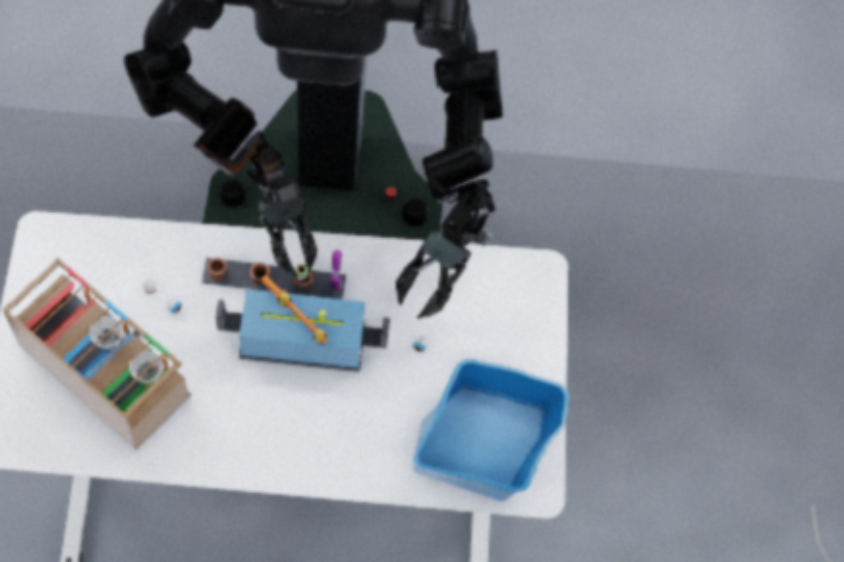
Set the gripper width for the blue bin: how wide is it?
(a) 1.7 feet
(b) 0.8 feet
b
